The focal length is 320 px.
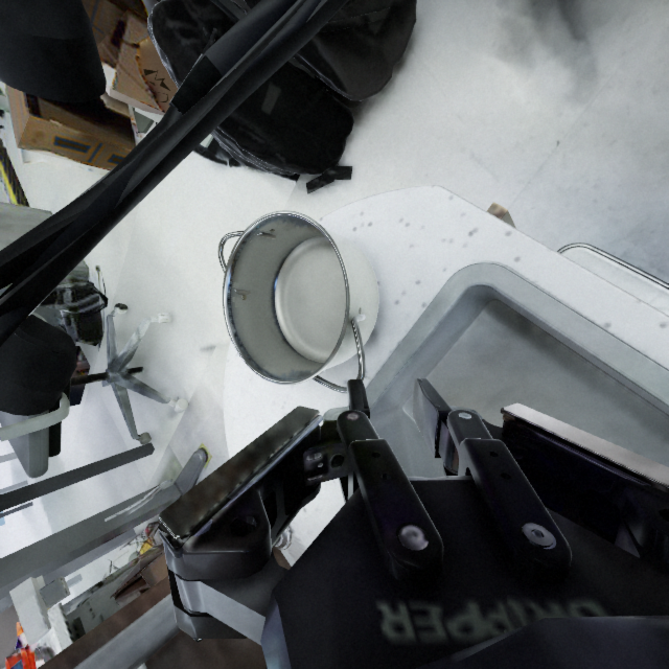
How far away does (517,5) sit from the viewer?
65.4 centimetres

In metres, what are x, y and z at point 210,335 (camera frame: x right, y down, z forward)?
(-0.516, 0.002, 1.328)

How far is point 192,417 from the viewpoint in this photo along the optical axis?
1.455 m

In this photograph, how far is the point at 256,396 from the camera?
355mm

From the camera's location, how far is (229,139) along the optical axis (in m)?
0.868

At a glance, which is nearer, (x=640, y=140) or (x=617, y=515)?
(x=617, y=515)

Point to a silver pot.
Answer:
[316, 307]

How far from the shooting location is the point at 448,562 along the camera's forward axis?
65mm

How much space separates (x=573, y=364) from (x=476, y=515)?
0.744ft

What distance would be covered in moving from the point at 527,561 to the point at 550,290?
17.9 centimetres

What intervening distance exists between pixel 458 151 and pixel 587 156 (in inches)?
9.86

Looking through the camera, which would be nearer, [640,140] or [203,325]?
[640,140]

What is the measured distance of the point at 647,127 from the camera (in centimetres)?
56.4

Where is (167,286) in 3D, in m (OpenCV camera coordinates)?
(-0.774, -0.221, 1.482)

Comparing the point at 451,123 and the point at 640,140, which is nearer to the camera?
the point at 640,140

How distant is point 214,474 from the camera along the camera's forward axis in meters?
0.083

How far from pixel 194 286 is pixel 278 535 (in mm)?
1415

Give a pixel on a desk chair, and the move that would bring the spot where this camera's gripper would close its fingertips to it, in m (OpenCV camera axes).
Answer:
[31, 443], offset (-1.125, 0.365, 0.991)

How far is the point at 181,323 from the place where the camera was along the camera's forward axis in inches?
56.85
